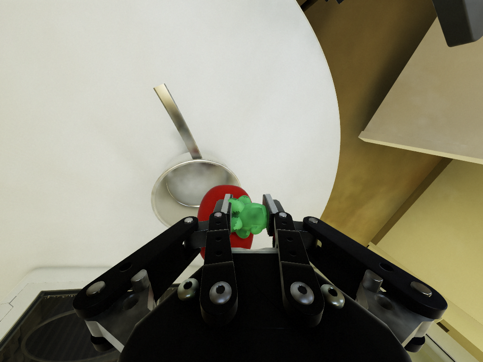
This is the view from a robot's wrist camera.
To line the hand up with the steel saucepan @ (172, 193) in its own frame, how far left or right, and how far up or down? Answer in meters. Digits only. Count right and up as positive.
[-0.149, -0.051]
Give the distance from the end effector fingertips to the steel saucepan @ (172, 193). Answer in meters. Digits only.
0.215
